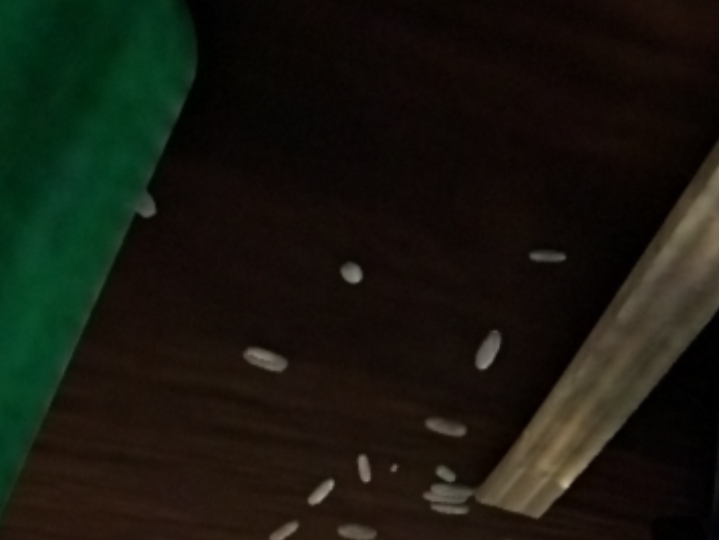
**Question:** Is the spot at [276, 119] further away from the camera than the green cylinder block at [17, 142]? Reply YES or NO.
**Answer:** YES.

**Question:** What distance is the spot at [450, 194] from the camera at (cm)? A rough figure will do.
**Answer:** 13

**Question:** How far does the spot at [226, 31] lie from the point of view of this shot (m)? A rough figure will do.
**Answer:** 0.12

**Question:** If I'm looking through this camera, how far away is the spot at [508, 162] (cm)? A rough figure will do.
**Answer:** 13

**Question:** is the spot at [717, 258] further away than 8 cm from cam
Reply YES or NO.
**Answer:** YES.

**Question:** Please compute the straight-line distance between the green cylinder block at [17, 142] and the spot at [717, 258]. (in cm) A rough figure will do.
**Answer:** 7

